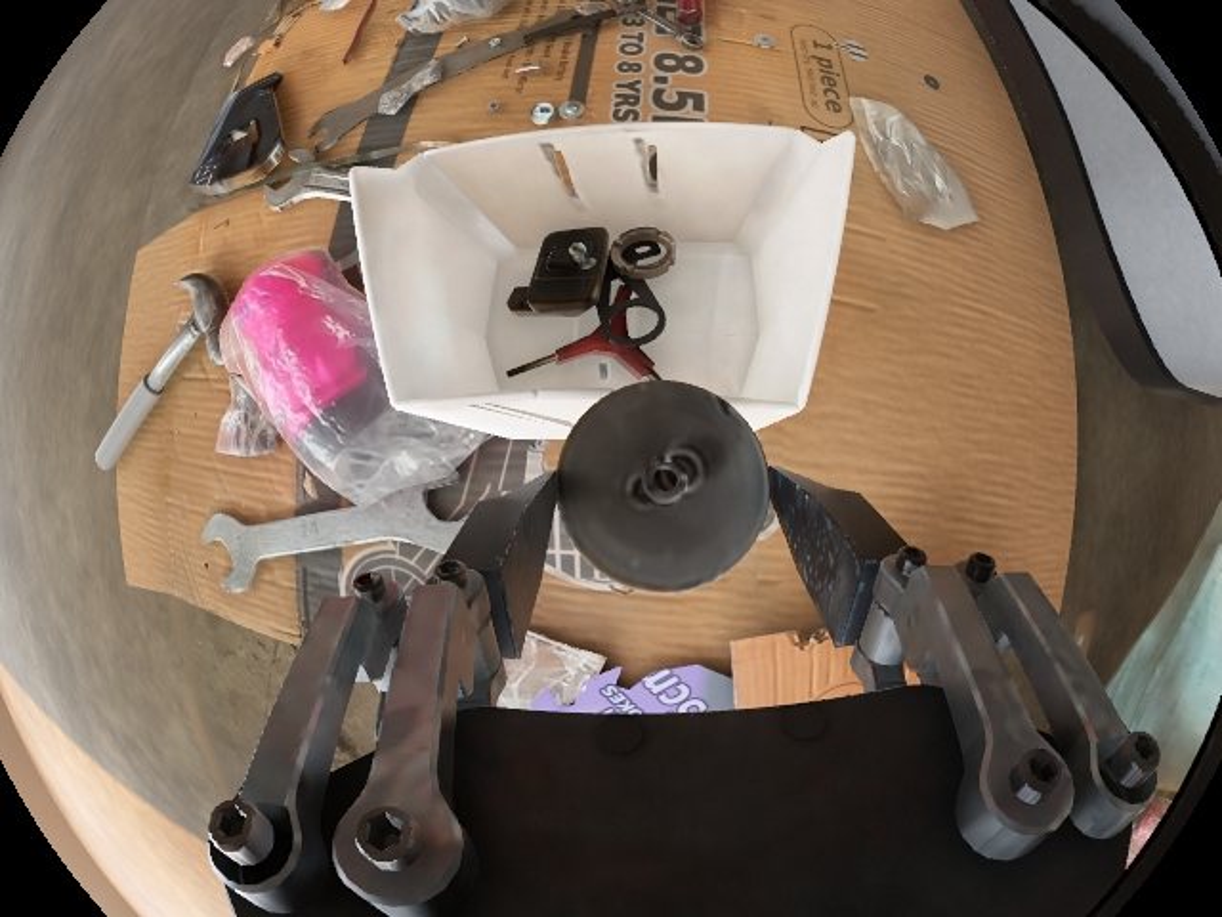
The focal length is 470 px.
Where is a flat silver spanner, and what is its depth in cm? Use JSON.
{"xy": [413, 518], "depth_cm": 29.5}
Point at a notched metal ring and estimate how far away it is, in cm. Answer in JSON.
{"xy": [653, 268], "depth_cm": 24.7}
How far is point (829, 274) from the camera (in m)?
0.139
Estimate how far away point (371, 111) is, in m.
0.281
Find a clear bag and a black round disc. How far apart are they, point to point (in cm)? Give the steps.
Clear bag: pixel (925, 184), depth ≈ 26.7 cm
Black round disc: pixel (673, 516), depth ≈ 12.3 cm
Gap in the image plane ≈ 32.7 cm
Depth gap = 26.7 - 12.3 = 14.4 cm
Total distance = sqrt(gap in the image plane^2 + depth gap^2) = sqrt(32.7^2 + 14.4^2) = 35.7 cm
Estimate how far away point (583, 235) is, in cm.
26.0
